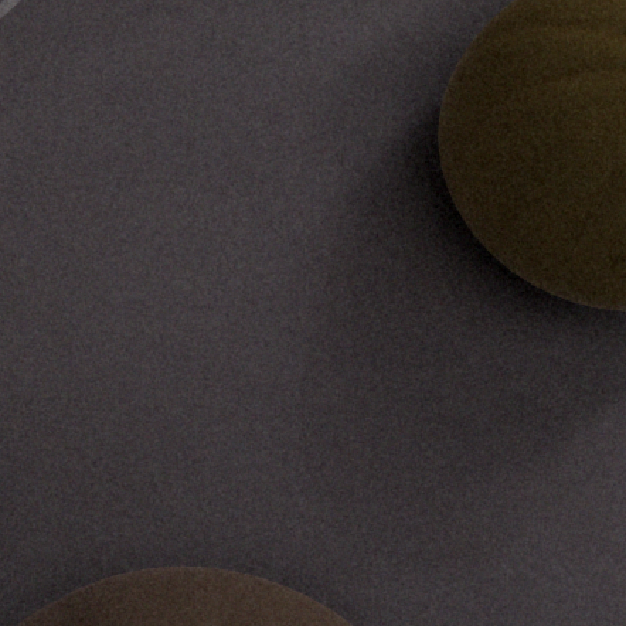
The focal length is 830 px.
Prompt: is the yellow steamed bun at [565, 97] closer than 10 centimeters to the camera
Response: no

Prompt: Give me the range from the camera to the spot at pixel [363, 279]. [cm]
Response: 14.3 centimeters

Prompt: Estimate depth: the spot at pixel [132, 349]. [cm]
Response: 13.3 centimeters

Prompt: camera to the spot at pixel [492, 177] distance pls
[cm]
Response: 12.8 centimeters

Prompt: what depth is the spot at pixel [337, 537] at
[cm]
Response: 13.2 centimeters

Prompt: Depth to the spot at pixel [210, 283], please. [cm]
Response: 13.8 centimeters

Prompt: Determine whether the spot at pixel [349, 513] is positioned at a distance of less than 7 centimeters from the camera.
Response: no

